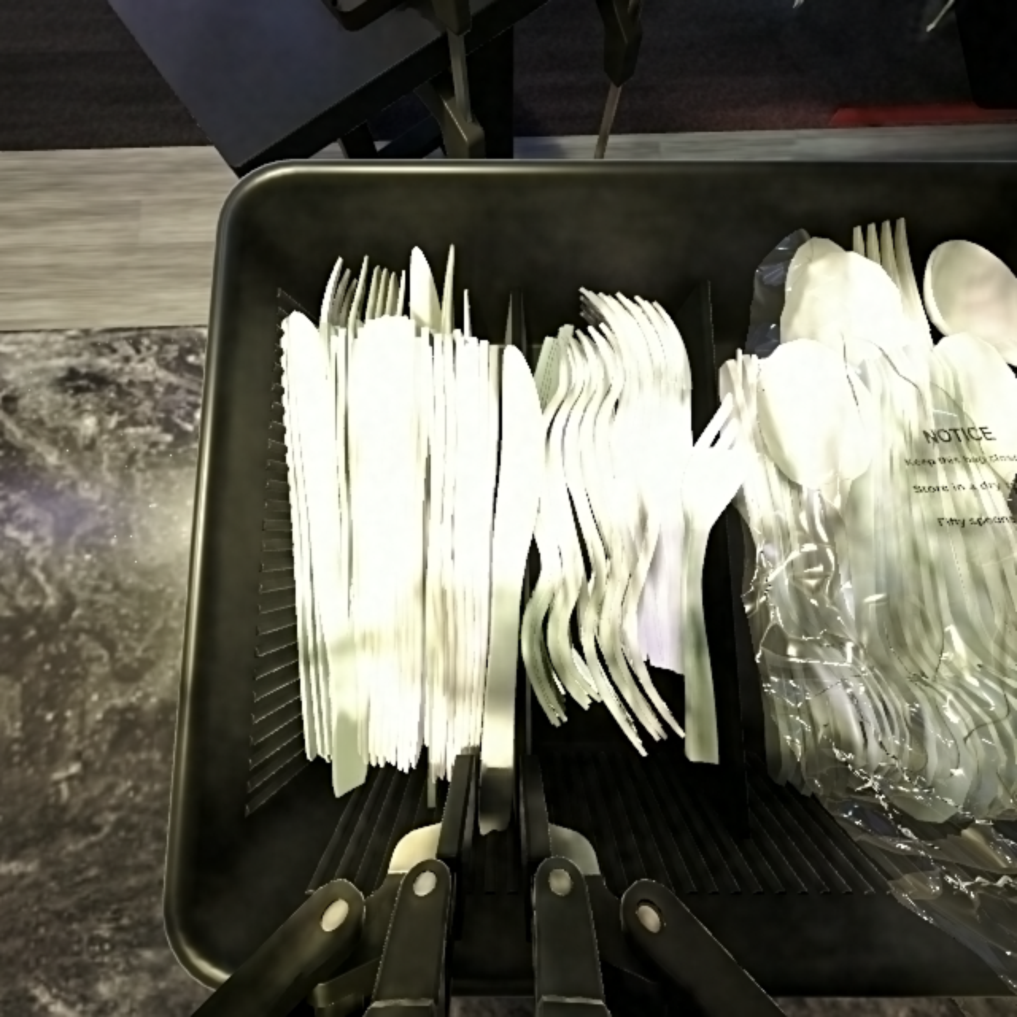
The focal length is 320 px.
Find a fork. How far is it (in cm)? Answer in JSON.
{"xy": [714, 491], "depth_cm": 12.2}
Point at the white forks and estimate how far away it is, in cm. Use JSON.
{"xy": [644, 429], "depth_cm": 12.7}
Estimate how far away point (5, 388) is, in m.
0.172
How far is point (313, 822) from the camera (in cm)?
12.0
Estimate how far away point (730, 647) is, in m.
0.122
